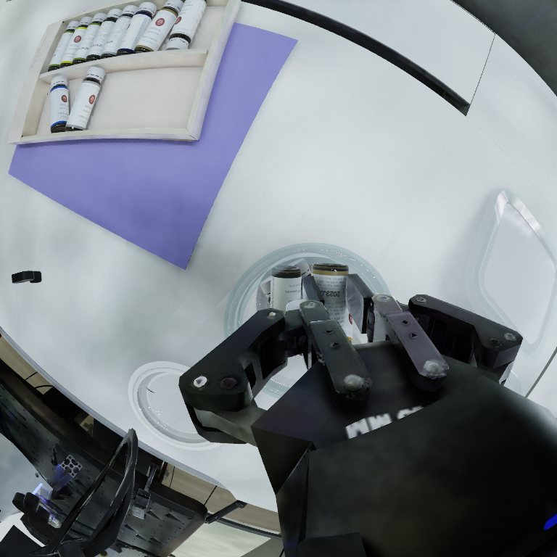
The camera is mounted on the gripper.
> For this image, determine the depth of the white bottle at <154, 27>. Report lengths in centimetres. Format: JSON
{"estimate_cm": 18.1}
> For this image, determine the depth of the purple sheet at <156, 211>. Report lengths in centimetres. Format: JSON
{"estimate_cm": 24.7}
> For this image, determine the depth of the spot at <534, 420>. Report lengths in centimetres. Format: JSON
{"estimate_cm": 2.9}
> For this image, determine the depth of the spot at <281, 183>. Report lengths in centimetres. Format: JSON
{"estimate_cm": 23.9}
> For this image, determine the depth of the spot at <265, 107>. Report lengths in centimetres. Format: JSON
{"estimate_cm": 22.4}
> For this image, determine the depth of the spot at <128, 71>. Report lengths in centimetres. Format: JSON
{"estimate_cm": 21.3}
